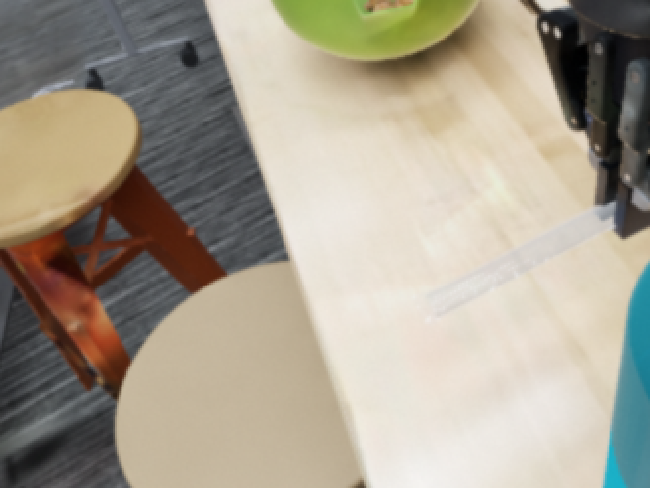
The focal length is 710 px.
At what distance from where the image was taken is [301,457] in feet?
2.395

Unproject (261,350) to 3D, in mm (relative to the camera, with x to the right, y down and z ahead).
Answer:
(-69, 122, 829)

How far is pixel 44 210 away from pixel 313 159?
0.651m

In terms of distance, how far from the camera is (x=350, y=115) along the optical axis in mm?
547

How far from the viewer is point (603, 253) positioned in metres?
0.406

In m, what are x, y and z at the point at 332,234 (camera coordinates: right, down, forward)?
(0.007, -0.007, 0.469)

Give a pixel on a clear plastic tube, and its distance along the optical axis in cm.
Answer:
[453,297], 33.2 cm

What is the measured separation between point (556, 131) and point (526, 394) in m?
0.207

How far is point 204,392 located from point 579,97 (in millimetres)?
588

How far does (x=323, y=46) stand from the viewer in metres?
0.544

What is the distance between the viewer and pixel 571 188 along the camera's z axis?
1.459ft

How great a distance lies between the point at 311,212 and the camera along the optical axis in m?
0.487

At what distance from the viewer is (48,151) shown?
114.5 centimetres

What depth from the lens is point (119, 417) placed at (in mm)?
817

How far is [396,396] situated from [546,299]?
0.102 metres
